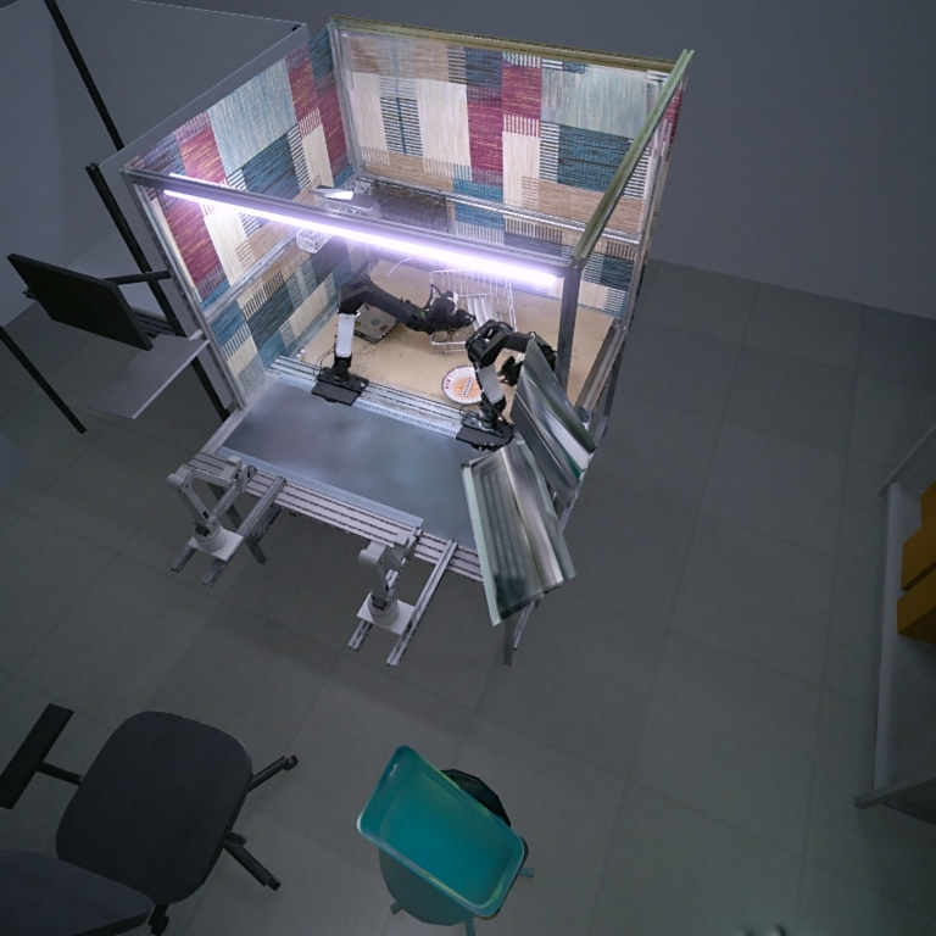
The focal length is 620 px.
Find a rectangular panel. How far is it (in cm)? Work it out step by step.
Pixel: (523, 557)
Edges: (475, 543), (556, 516)
Apparent size = sqrt((556 - 475)^2 + (543 - 516)^2) = 85 px
Actual size ≈ 22.0 cm
Distance from the camera = focal length * actual size / apparent size = 620 * 22.0 / 85 = 160.5 cm
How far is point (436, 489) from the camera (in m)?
2.103
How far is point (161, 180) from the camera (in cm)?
158.5
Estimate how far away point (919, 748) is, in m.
2.028
